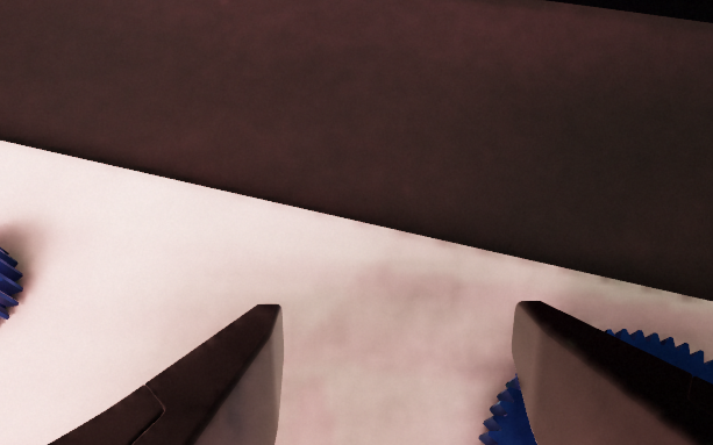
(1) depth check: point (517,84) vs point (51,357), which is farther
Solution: point (517,84)
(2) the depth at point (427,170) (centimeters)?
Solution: 16.5
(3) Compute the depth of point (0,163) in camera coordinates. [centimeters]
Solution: 15.7
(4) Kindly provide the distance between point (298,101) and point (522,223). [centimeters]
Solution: 6.7
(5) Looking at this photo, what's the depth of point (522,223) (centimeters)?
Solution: 15.9
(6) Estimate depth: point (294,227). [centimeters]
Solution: 15.1
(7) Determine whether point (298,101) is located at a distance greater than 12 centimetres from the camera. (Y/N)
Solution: Y
